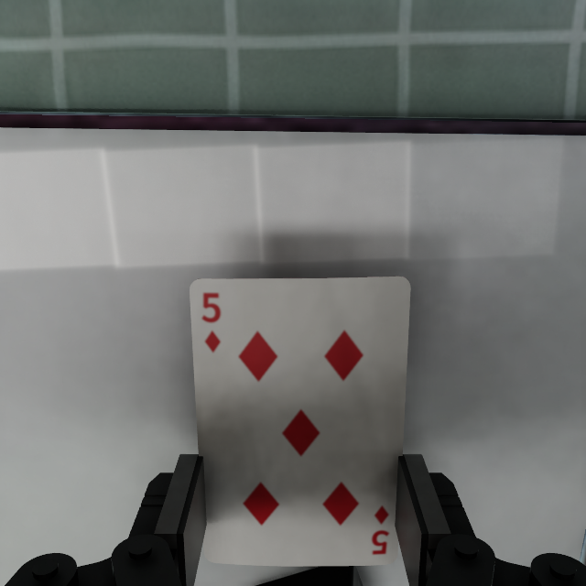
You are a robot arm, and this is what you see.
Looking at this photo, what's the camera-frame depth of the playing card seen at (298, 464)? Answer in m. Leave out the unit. 0.177
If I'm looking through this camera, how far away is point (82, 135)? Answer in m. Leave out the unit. 0.179
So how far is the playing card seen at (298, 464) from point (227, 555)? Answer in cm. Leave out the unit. 3.6
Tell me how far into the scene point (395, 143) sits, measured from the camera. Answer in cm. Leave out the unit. 18.1
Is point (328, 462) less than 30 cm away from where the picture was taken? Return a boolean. true
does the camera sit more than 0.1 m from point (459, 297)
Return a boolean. true
